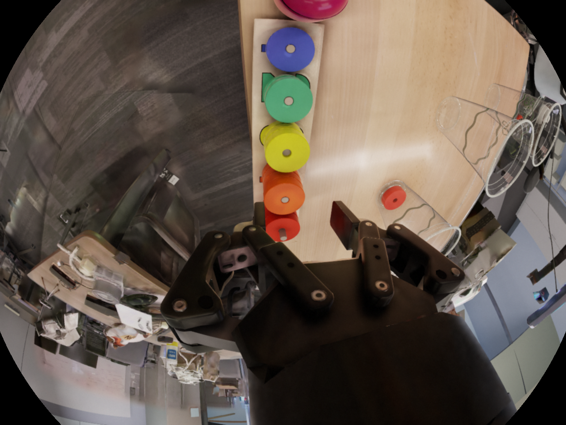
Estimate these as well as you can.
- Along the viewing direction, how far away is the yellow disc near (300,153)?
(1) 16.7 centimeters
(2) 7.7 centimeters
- 1
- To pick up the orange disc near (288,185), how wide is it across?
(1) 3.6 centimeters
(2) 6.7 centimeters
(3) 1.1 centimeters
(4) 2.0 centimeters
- 1
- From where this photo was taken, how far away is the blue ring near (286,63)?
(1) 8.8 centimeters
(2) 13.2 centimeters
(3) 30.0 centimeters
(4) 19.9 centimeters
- 2
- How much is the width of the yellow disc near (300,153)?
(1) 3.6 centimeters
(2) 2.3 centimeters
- 1
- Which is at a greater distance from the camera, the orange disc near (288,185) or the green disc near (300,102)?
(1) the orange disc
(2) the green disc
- 1
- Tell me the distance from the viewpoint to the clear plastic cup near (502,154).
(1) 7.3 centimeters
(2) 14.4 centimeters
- 2
